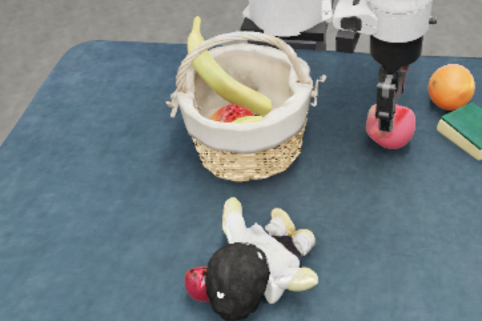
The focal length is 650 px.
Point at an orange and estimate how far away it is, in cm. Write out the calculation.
Location: (450, 81)
Edge pixels: (430, 97), (472, 76)
Size in pixels = √((472 − 430)² + (97 − 76)²) = 47 px
Actual size ≈ 7.7 cm
Depth = focal length × actual size / size in pixels = 650 × 7.7 / 47 = 106.5 cm
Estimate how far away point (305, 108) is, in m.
0.974
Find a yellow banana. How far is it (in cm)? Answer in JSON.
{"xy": [209, 72], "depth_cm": 102.0}
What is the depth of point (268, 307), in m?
0.871
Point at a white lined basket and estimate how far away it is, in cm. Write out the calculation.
Location: (260, 145)
Edge pixels: (217, 176), (265, 33)
Size in pixels = √((265 − 217)² + (176 − 33)²) = 151 px
Actual size ≈ 24.0 cm
Depth = focal length × actual size / size in pixels = 650 × 24.0 / 151 = 103.3 cm
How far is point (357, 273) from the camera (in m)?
0.900
